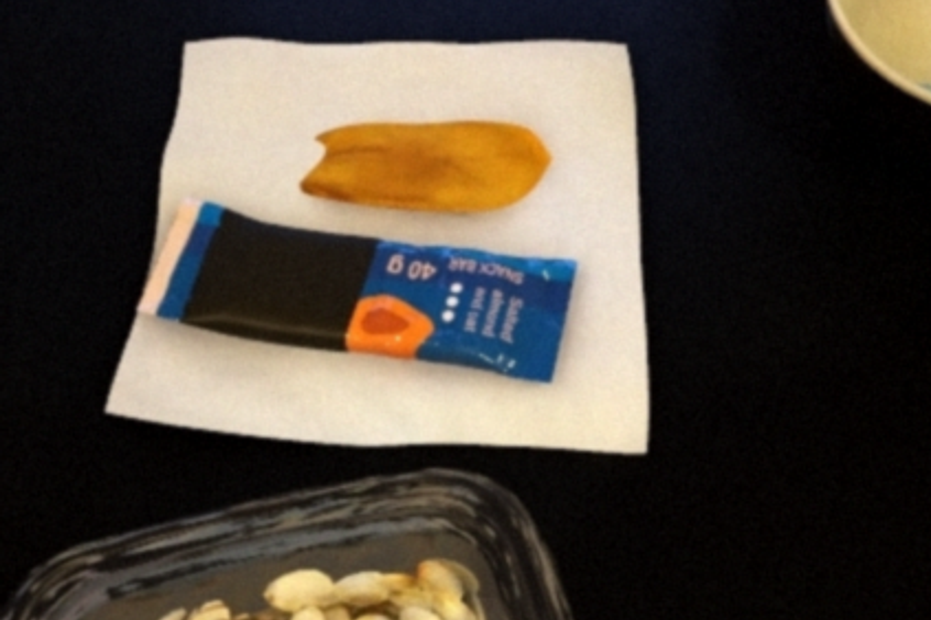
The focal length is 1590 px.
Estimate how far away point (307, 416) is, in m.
0.505
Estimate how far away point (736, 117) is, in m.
0.578
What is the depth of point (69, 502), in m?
0.490
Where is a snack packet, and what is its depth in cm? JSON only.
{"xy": [362, 311], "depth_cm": 51.1}
